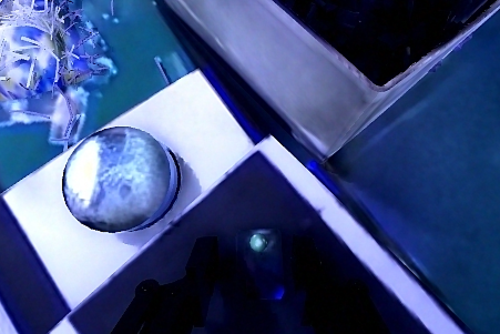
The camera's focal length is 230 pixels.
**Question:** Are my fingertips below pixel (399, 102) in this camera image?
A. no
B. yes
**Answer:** B.

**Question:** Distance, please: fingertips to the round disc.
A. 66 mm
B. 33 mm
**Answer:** A.

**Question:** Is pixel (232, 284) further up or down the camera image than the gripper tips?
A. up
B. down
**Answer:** B.

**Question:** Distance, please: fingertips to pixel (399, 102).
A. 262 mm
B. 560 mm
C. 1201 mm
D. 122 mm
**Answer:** D.

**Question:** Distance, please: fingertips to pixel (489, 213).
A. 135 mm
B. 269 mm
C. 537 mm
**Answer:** A.

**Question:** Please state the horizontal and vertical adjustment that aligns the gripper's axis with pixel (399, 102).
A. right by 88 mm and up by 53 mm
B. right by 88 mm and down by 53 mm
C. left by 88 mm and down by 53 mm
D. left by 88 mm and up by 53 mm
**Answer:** A.

